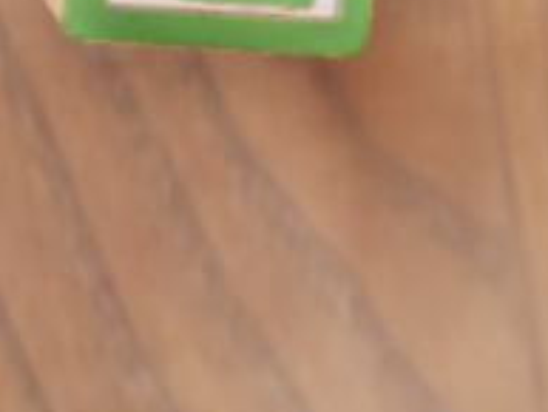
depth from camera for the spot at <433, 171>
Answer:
230 mm
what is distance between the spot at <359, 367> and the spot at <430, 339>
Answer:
9 mm
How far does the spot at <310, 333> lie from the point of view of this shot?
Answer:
232 mm
